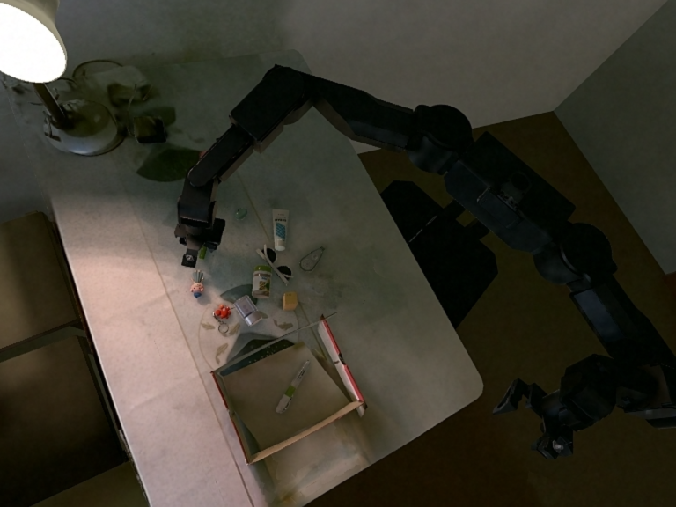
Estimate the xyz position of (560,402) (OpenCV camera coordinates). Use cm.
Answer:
(40.0, 26.8, 73.8)

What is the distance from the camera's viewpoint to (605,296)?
34.11 inches

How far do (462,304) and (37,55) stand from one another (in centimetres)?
152.7

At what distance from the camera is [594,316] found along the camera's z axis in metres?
0.886

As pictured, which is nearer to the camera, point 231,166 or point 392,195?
point 231,166

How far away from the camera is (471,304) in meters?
1.697

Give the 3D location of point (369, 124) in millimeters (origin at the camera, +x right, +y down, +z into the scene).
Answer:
(68, -281, 895)

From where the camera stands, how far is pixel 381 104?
2.966ft

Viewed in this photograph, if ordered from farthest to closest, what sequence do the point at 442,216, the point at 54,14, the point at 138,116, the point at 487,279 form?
the point at 487,279 > the point at 442,216 > the point at 138,116 > the point at 54,14

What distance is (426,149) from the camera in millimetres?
921

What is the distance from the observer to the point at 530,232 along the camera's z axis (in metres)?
0.889

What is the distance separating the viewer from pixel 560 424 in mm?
761

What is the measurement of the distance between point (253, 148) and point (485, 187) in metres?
0.519

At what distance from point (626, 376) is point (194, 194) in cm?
90.4

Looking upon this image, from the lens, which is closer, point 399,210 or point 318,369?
point 318,369

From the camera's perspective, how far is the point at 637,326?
855 mm

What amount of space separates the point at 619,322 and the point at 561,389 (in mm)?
237
